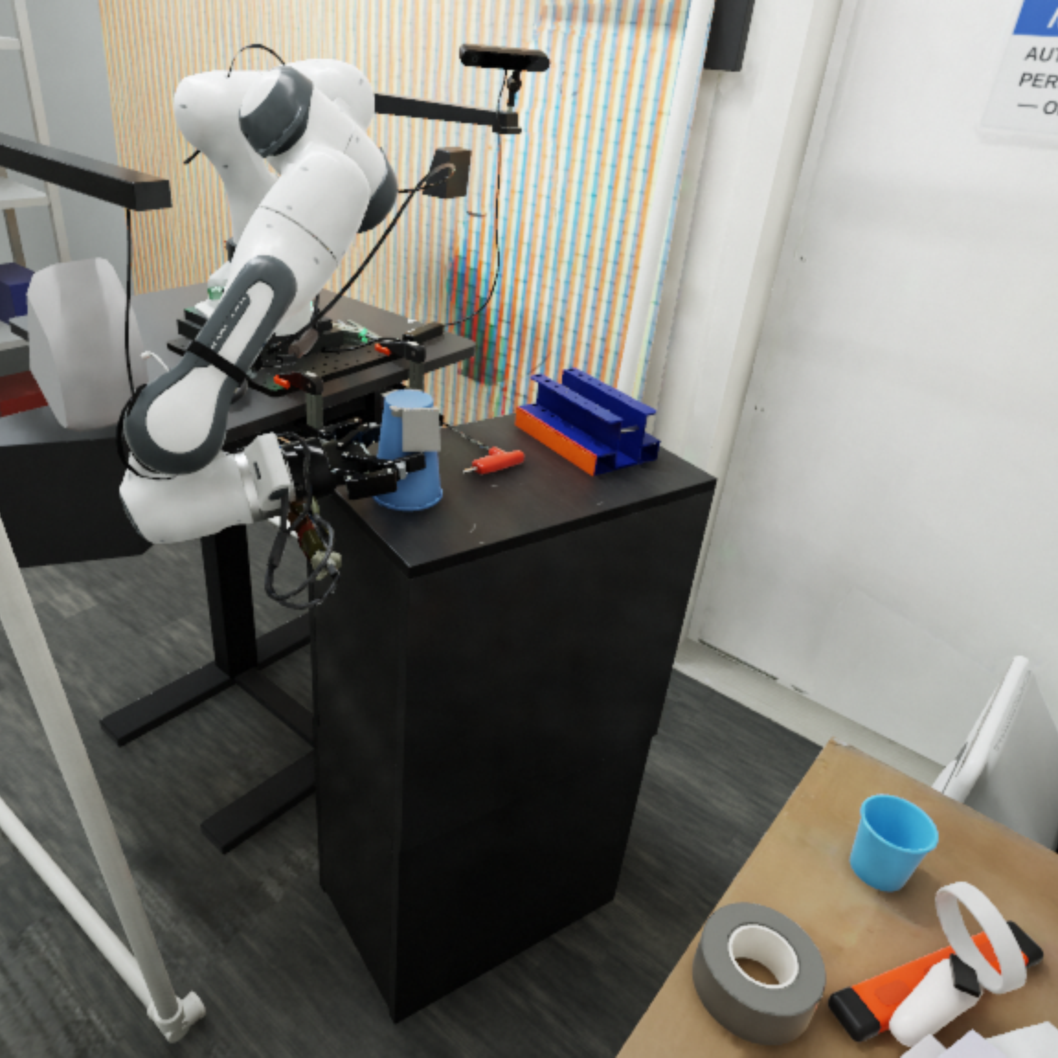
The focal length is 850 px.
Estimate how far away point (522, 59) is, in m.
1.577
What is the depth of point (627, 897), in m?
1.702
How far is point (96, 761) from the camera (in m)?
1.931
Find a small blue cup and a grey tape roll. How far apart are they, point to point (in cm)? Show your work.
Small blue cup: at (897, 856), depth: about 88.4 cm
Grey tape roll: at (805, 976), depth: about 77.8 cm
Gap in the image plane: about 15.5 cm
Depth gap = 88.4 - 77.8 = 10.6 cm
Straight-line distance = sqrt(gap in the image plane^2 + depth gap^2) = sqrt(15.5^2 + 10.6^2) = 18.8 cm
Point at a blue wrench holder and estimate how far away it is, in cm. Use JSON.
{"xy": [618, 434], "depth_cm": 116.8}
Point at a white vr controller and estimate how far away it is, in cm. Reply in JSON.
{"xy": [926, 1014], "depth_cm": 75.6}
